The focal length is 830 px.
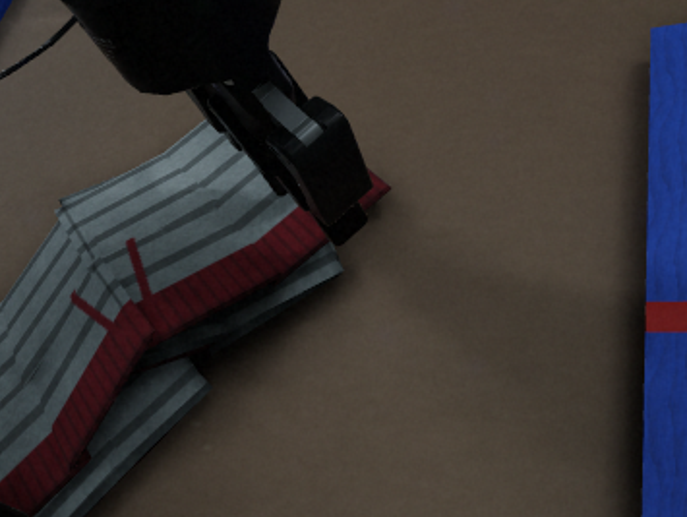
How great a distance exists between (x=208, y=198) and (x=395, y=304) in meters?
0.14

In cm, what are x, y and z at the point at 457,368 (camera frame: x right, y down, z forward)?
(5.3, 5.1, 38.8)

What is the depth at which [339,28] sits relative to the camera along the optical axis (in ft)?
1.82

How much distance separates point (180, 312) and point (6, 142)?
306mm

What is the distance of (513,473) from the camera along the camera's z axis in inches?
13.84

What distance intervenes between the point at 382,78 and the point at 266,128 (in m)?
0.19

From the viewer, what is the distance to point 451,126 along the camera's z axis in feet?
1.54

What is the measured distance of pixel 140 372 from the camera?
0.43 metres

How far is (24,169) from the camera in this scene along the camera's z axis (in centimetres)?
60.9

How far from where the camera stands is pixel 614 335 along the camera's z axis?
368 millimetres

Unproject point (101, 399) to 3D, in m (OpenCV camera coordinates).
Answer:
(-0.122, 0.071, 0.412)

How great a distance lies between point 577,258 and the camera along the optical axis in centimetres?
39.6

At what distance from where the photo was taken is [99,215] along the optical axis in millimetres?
504

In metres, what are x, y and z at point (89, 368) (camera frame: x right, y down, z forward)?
(-0.133, 0.058, 0.428)

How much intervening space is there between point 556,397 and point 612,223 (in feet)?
0.30

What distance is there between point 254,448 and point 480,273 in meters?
0.14

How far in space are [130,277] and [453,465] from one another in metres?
0.20

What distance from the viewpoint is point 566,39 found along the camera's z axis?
0.47m
